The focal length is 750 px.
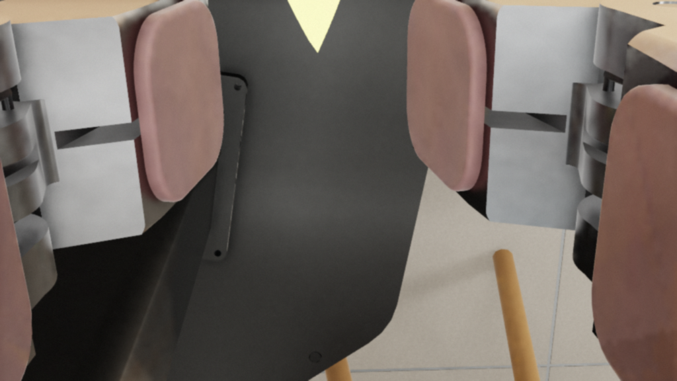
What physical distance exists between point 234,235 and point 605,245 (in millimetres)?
643

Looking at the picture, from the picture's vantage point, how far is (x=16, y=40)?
0.099 m

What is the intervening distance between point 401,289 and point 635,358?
3.176 ft

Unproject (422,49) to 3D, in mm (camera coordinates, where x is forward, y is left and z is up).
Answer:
(129, -15, 24)

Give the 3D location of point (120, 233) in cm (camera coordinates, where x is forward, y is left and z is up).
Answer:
(11.3, 3.3, -0.6)

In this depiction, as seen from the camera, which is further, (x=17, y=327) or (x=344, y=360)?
(x=344, y=360)

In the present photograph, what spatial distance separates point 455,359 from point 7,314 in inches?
41.24

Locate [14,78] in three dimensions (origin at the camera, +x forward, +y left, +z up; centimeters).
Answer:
(9.2, 4.0, 1.4)

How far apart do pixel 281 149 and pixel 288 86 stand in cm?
5.8

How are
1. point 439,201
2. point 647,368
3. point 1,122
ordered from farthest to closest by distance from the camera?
point 439,201, point 1,122, point 647,368

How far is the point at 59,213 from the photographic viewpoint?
109 millimetres

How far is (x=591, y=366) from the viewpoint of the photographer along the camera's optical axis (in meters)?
1.089

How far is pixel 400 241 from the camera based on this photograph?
0.715 meters

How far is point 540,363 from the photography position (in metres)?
1.084

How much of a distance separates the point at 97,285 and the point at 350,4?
37.5 centimetres

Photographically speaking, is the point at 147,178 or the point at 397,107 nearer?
the point at 147,178

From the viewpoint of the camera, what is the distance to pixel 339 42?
0.641 metres

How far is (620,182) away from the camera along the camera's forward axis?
2.89 inches

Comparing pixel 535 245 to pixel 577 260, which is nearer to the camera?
pixel 577 260

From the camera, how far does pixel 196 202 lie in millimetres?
511

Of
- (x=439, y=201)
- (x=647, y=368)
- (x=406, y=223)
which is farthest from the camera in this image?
(x=439, y=201)

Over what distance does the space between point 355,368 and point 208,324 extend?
388 millimetres

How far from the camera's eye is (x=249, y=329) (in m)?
0.747
